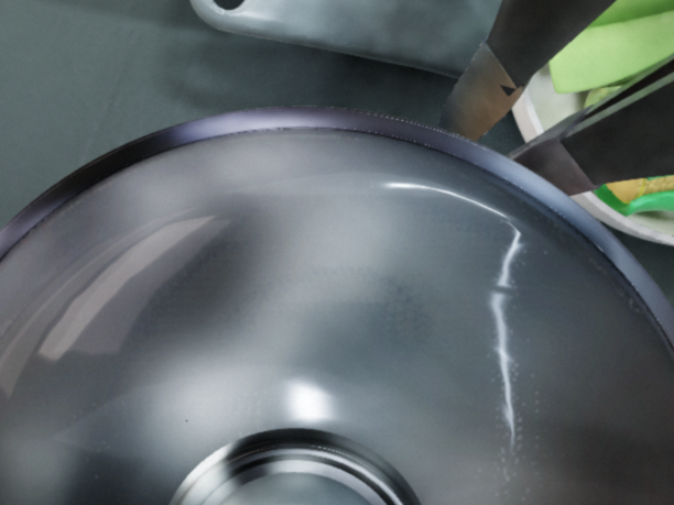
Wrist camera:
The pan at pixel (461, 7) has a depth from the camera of 26.0 cm.
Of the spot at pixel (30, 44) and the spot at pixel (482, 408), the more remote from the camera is the spot at pixel (30, 44).
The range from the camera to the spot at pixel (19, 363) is 11.8 cm.
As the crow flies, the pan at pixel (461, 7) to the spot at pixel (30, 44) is 12.5 cm.
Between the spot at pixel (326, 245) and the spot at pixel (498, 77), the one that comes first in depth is the spot at pixel (326, 245).
